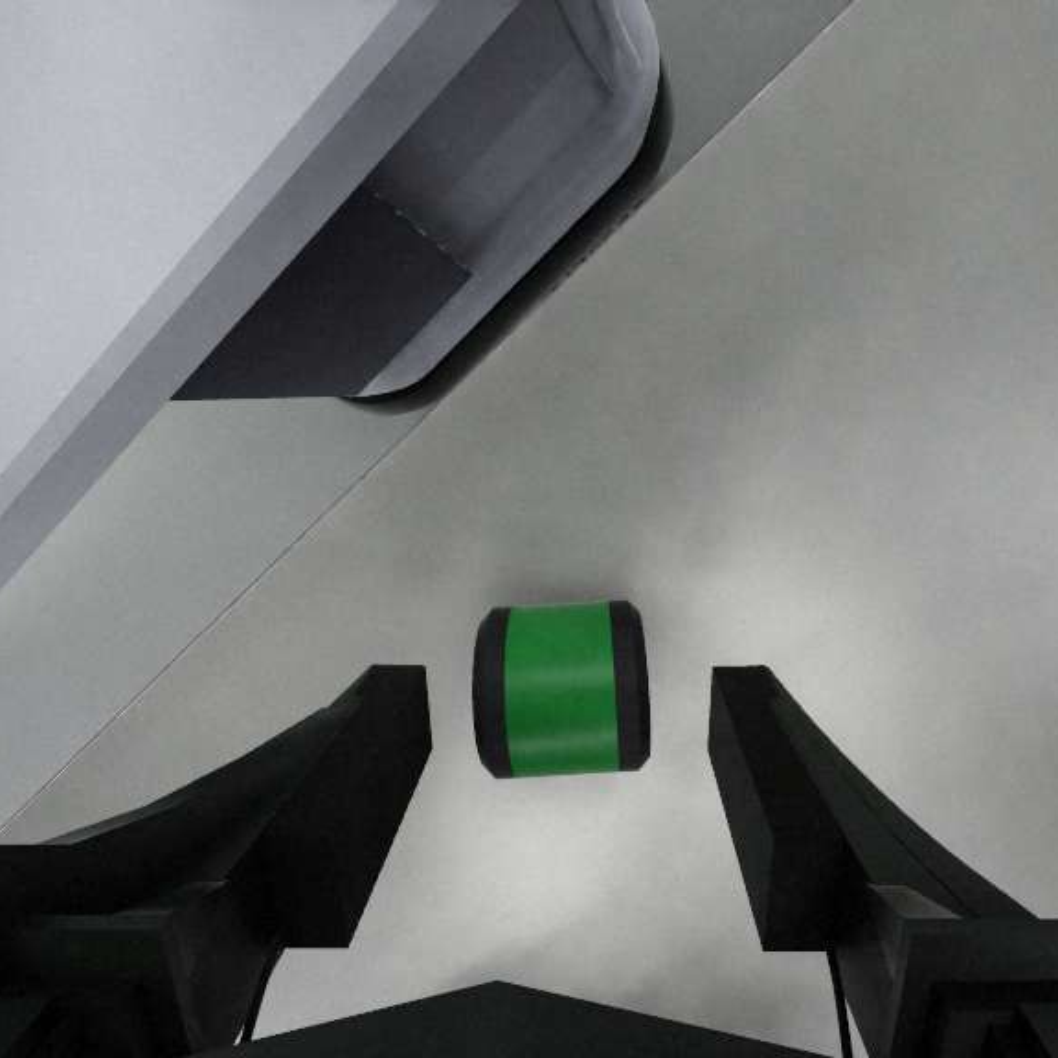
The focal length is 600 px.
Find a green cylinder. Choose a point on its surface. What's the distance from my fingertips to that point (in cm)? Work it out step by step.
Where the fingertips would meet: at (569, 705), depth ≈ 12.9 cm
Green cylinder: at (529, 693), depth ≈ 12.1 cm
Ahead = object depth - fingertip depth = 12.1 - 12.9 = -0.8 cm
Right of the fingertips ≈ -0.8 cm
Down from the fingertips ≈ -0.4 cm
Distance = √(ahead² + right² + down²) = √((-0.8)² + (-0.8)² + (-0.4)²) = 1.2 cm
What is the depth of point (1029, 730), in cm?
16.9
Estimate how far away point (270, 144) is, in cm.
16.6
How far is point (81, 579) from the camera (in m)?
0.982
